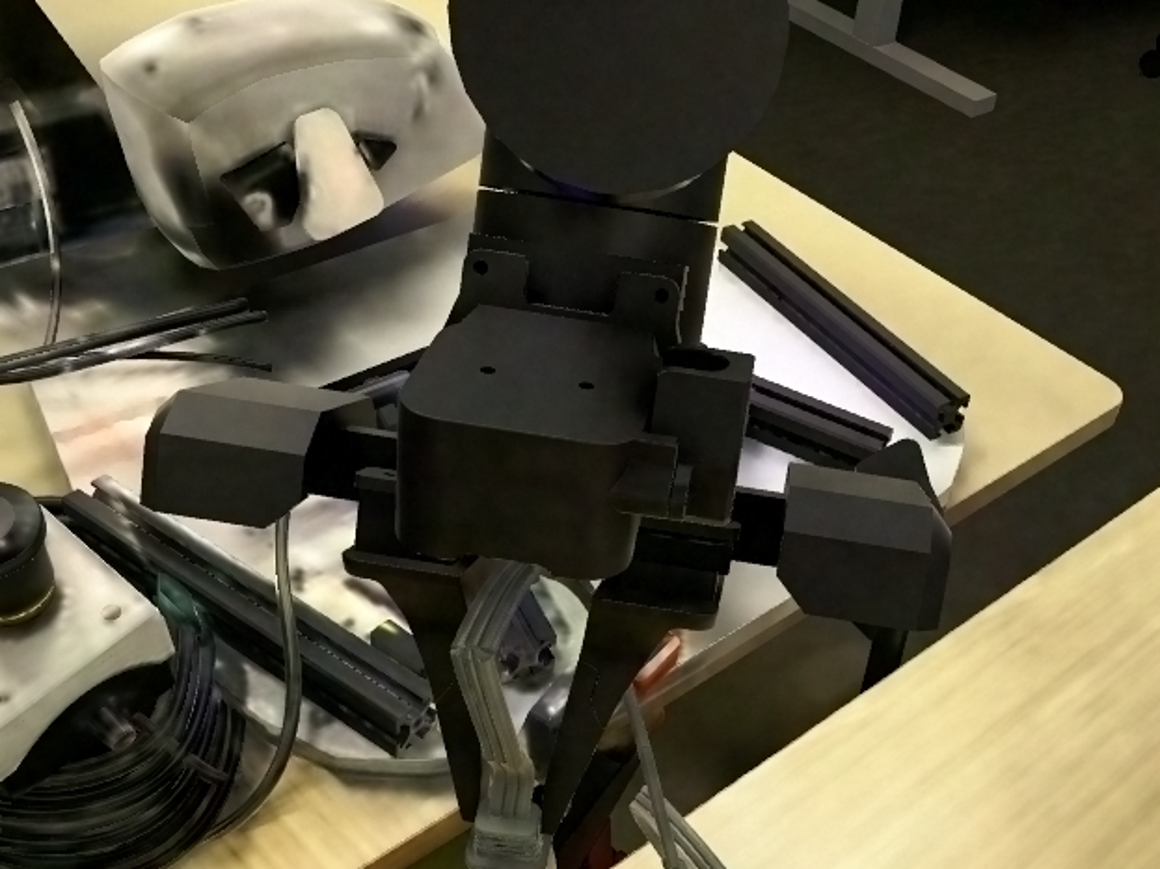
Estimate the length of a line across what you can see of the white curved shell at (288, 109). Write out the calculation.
Physical size ≈ 18.8 cm
Endpoints: (134, 181), (442, 39)
Size in pixels = √((442 - 134)² + (181 - 39)²) = 339 px
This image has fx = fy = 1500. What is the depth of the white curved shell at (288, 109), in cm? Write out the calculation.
Distance = focal length × physical size / size in pixels = 1500 × 18.8 / 339 = 83.2 cm
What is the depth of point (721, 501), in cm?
29.4
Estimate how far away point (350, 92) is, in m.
0.816
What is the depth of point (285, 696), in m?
0.613
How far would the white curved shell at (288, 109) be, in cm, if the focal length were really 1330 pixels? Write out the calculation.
Distance = focal length × physical size / size in pixels = 1330 × 18.8 / 339 = 73.8 cm
